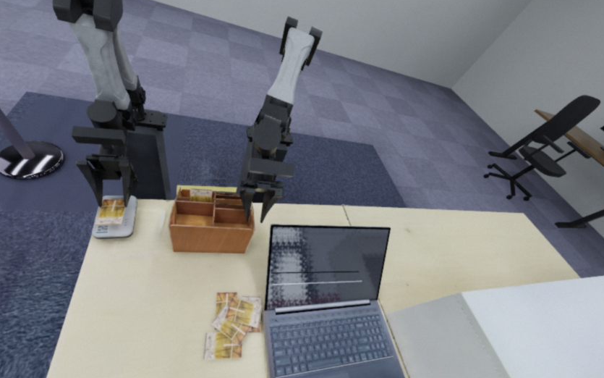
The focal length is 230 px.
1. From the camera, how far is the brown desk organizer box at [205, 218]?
Seen from the camera, the brown desk organizer box at [205, 218] lies at a depth of 0.584 meters.
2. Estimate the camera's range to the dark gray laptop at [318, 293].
From the lens, the dark gray laptop at [318, 293] is about 0.608 meters away.
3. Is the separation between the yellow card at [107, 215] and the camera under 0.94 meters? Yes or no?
Yes.
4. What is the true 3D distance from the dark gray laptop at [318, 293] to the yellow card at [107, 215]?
The distance from the dark gray laptop at [318, 293] to the yellow card at [107, 215] is 0.582 meters.
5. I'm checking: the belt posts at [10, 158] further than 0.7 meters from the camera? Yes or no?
Yes.
